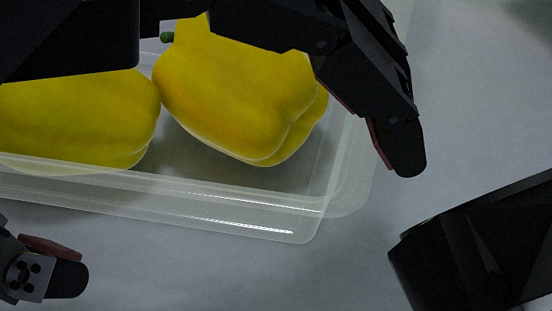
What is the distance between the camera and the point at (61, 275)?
Approximately 88.0 cm.
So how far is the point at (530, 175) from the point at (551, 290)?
Approximately 61.6 cm.
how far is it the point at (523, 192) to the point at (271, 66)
Approximately 57.5 cm.
